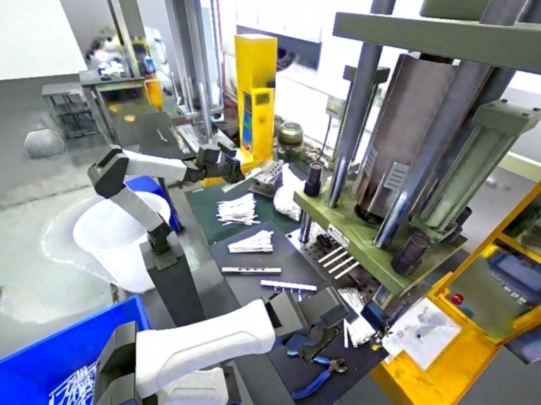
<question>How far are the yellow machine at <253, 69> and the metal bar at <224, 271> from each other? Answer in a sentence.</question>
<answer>A string stretched from the yellow machine at <253, 69> to the metal bar at <224, 271> would measure 105.4 centimeters.</answer>
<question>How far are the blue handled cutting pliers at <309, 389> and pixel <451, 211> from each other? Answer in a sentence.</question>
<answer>The distance from the blue handled cutting pliers at <309, 389> to pixel <451, 211> is 55.1 centimeters.</answer>
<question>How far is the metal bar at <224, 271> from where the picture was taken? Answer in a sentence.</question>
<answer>The distance from the camera to the metal bar at <224, 271> is 85.6 centimeters.</answer>
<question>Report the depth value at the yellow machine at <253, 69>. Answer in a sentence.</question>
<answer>From the lens, the yellow machine at <253, 69> is about 129.1 centimeters away.</answer>
